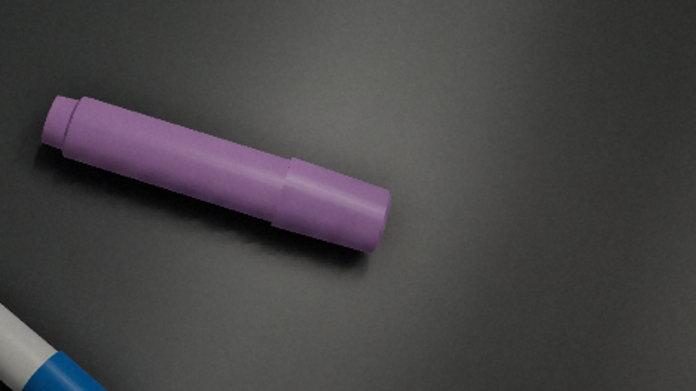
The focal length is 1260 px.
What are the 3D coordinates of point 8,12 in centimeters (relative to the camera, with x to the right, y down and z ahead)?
(-8.6, -4.6, 31.8)

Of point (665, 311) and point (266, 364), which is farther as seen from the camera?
point (665, 311)

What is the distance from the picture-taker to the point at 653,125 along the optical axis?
0.34 meters

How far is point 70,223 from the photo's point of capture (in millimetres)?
299

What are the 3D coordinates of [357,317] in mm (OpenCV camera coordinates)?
(2, 29, 303)

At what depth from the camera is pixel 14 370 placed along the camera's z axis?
10.63 inches

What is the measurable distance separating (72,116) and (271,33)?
6.1 centimetres

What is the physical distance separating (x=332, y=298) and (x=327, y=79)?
6.0cm

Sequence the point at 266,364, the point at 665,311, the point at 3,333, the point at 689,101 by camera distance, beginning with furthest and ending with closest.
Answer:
the point at 689,101 → the point at 665,311 → the point at 266,364 → the point at 3,333

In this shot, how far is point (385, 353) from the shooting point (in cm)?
30.1

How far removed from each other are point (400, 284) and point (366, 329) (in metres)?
0.01

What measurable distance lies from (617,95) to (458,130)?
0.155 feet

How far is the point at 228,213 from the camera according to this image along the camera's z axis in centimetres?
30.7

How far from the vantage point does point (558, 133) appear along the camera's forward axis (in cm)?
33.4

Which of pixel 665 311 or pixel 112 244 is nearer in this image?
pixel 112 244

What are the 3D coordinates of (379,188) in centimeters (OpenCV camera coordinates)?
(0.8, -0.2, 30.6)

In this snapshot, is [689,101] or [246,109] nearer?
[246,109]

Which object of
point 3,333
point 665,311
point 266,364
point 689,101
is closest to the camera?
point 3,333

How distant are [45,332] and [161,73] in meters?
0.07

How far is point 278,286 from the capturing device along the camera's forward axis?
0.30m

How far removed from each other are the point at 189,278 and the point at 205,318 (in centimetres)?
1.1

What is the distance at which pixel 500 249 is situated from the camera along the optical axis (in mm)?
317

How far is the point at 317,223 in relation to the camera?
11.74 inches
